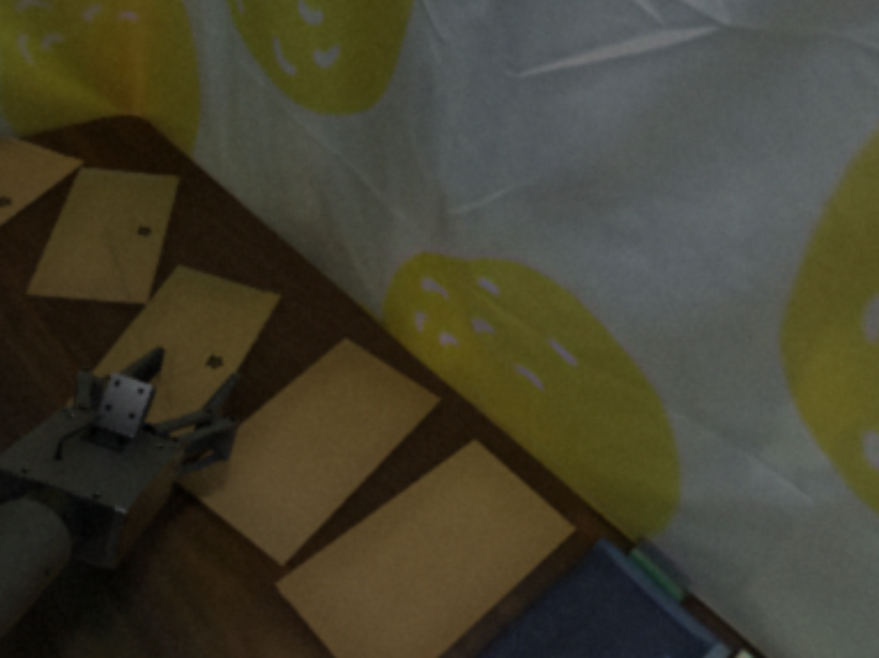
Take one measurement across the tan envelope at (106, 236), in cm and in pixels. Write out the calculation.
Actual span ≈ 11.1 cm
Opposite edges: (55, 223), (161, 250)
Span in pixels = √((161 - 55)² + (250 - 223)²) = 109 px
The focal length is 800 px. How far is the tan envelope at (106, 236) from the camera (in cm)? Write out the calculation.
Depth = focal length · actual span / span in pixels = 800 · 11.1 / 109 = 81.5 cm
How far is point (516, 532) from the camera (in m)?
0.609
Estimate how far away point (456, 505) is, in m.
0.620
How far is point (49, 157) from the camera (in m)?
0.885
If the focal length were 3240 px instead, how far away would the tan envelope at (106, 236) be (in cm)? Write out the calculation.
Depth = focal length · actual span / span in pixels = 3240 · 11.1 / 109 = 329.9 cm
